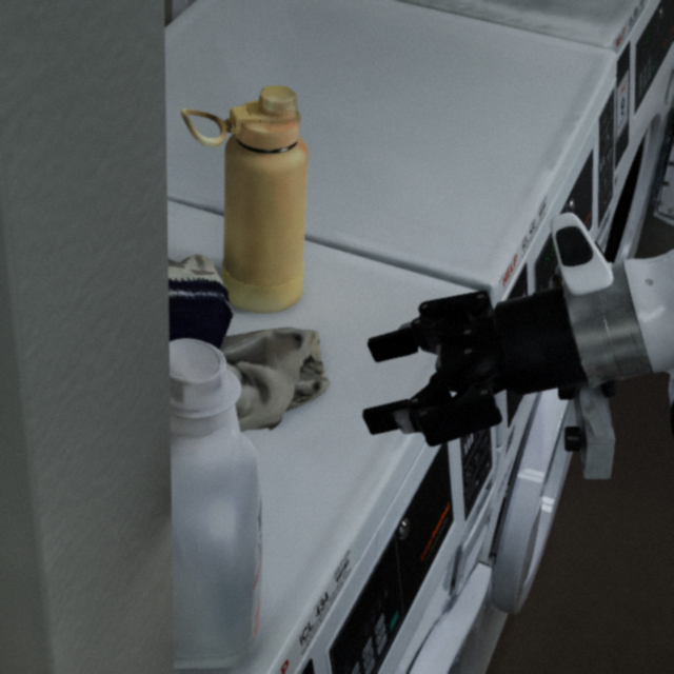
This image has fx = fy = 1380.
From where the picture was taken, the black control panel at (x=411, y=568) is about 1504 millimetres away.
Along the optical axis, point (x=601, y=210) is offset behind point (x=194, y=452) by 1124 millimetres.
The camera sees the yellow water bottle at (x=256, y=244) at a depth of 1523 millimetres.
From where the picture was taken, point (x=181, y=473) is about 1068 millimetres away.
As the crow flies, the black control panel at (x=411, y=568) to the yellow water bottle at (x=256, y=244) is 392 millimetres.
